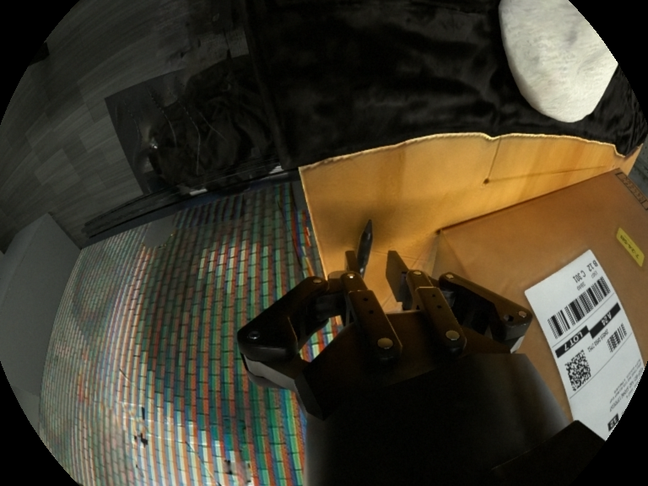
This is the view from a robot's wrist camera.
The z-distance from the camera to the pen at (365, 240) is 17.1 cm.
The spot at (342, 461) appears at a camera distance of 3.2 cm.
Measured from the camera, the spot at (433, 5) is 6.2 cm away.
